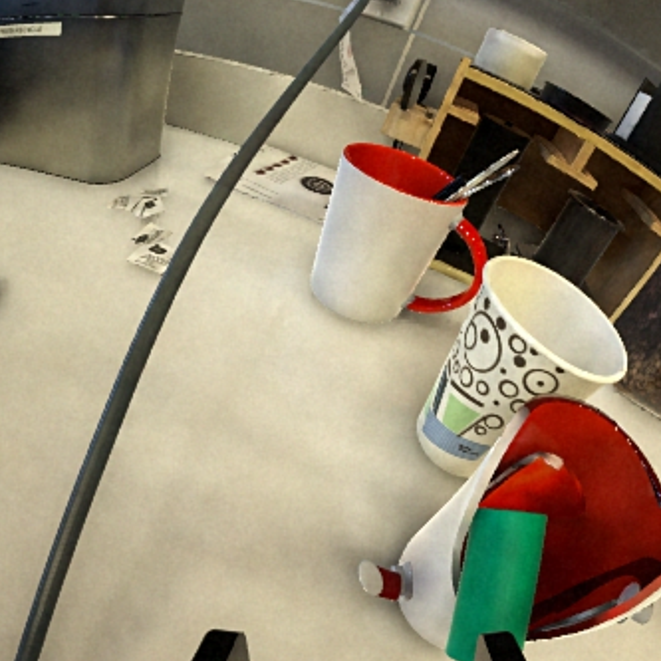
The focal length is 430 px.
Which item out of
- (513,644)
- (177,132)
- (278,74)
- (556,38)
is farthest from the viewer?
(177,132)

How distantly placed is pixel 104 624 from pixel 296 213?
37.5 centimetres

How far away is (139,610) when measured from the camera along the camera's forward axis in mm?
144

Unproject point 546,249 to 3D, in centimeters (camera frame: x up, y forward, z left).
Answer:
(8.9, 40.3, -22.4)

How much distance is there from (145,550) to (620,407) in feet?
1.35

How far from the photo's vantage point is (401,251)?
0.27 metres

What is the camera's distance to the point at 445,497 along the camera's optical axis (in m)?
0.23

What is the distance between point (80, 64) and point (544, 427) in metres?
0.44

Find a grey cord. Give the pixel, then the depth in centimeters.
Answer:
(24, 652), 8.8 centimeters

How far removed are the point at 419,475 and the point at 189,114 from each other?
20.84 inches

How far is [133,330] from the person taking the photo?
257 millimetres

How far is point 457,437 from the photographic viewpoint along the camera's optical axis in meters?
0.22

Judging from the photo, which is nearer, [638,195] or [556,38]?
[556,38]

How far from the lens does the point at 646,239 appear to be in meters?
0.35

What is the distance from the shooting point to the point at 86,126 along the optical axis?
32.8 centimetres

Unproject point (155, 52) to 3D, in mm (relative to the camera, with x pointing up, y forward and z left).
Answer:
(268, 330, 171)

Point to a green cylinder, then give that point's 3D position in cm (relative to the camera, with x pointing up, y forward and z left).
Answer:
(493, 580), at (-8.6, 12.2, -5.5)

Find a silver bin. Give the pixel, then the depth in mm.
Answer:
[76,40], 274 mm

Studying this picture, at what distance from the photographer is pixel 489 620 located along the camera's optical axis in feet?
0.38

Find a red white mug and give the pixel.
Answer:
(421, 582)

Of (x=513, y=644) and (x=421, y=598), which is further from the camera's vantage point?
(x=421, y=598)
